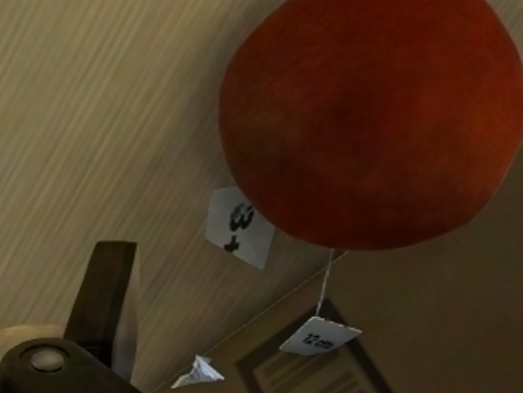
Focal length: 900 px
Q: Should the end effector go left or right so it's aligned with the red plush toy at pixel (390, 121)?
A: Right, that's it.
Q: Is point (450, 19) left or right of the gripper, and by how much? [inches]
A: About 1.0 in right, I think.
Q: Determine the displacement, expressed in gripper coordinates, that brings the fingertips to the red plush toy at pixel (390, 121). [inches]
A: Go 0.4 in right, 0.6 in up and 1.7 in forward.
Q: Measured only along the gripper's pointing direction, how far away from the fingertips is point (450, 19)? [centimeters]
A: Something like 5.6 cm.
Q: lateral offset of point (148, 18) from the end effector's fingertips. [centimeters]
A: Just about 4.8 cm left.
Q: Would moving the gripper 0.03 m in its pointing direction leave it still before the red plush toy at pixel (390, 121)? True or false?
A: true
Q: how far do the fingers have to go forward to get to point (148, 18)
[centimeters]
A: Approx. 9.5 cm.
